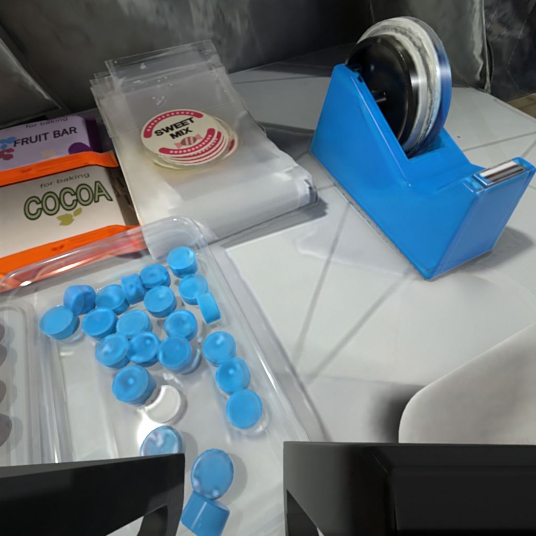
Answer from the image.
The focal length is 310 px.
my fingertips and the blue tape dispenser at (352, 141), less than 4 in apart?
No.

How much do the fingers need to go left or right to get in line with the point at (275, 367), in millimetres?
Maybe 14 mm to the right.

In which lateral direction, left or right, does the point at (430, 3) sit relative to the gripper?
Right, I think.

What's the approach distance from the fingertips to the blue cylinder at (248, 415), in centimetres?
Around 7.0 cm forward.

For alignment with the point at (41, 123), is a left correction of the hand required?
Yes.

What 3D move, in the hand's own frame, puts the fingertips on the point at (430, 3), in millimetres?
Move the gripper 176 mm to the right, 357 mm up and 185 mm forward.

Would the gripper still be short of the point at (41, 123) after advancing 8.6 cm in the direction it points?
Yes.

